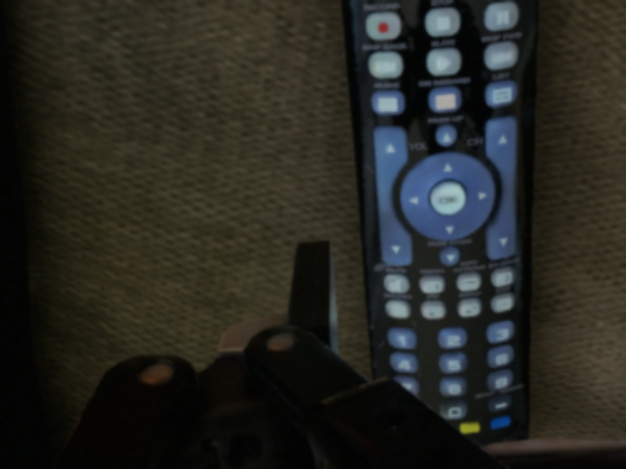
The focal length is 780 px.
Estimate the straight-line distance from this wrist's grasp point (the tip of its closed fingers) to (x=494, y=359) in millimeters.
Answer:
67

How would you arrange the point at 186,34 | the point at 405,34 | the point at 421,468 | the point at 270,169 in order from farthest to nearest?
1. the point at 270,169
2. the point at 186,34
3. the point at 405,34
4. the point at 421,468

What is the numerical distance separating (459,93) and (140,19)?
8.9 centimetres

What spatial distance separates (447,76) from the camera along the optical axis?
0.633ft

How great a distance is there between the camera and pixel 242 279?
9.89 inches

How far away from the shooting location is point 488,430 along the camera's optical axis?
24.0 cm

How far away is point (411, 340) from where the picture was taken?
0.743 ft

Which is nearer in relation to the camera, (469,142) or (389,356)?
(469,142)

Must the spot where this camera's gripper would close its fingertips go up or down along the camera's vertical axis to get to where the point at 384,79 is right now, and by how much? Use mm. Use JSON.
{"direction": "up", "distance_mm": 44}

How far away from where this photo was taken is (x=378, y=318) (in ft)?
0.75

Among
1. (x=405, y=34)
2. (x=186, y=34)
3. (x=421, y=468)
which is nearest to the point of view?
(x=421, y=468)

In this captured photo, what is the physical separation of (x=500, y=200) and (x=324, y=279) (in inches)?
3.25

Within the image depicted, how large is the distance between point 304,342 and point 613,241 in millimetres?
164

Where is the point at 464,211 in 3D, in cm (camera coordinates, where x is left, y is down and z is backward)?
(-4.0, -0.6, -20.8)

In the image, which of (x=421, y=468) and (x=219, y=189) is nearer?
(x=421, y=468)

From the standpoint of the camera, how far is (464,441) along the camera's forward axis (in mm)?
89

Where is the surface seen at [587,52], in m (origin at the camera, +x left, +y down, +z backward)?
(-0.079, -0.052, -0.223)

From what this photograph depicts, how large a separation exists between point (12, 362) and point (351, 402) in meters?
0.15

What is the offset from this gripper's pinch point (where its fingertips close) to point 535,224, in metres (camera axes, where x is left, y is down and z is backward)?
(-0.031, -0.008, -0.076)

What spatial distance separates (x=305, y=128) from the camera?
232mm

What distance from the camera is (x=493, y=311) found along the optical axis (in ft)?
0.73

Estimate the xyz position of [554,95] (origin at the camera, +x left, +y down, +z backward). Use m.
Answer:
(-0.071, -0.041, -0.229)

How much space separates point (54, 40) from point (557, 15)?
0.14 m

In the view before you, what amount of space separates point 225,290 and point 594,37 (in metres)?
0.14

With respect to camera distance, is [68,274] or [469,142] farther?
[68,274]

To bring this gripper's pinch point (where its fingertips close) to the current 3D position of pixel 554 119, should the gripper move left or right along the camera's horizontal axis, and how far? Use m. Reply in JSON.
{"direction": "right", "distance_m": 0.033}

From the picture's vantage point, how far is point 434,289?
0.714 ft
